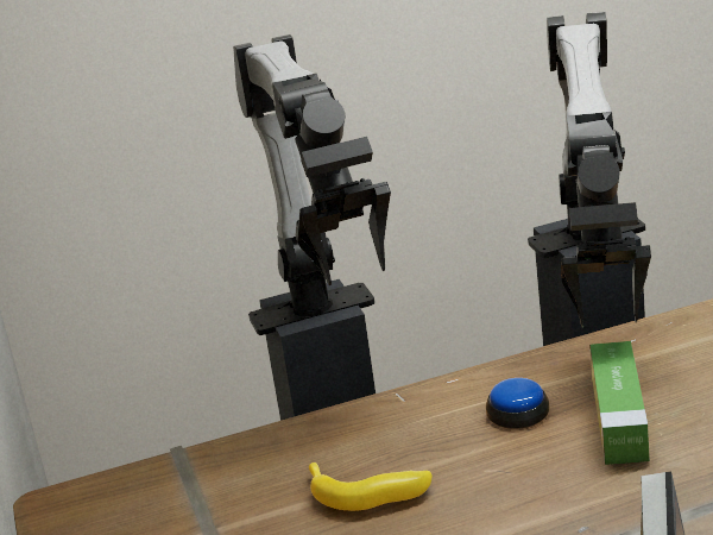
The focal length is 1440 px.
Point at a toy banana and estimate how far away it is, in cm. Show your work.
Position in the image: (392, 485)
Endpoints: (310, 485), (422, 493)
Span in the image = √((422 − 310)² + (493 − 485)²) = 112 px
Physical span ≈ 14.7 cm
Depth = focal length × physical span ÷ span in the image = 1440 × 14.7 ÷ 112 = 189.0 cm
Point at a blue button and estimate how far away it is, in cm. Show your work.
Position in the image: (508, 407)
Endpoints: (486, 403), (549, 403)
Span in the image = 549 − 486 = 63 px
Physical span ≈ 8.7 cm
Depth = focal length × physical span ÷ span in the image = 1440 × 8.7 ÷ 63 = 198.9 cm
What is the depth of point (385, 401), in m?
2.071
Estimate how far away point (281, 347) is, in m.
2.299
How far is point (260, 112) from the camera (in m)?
2.229
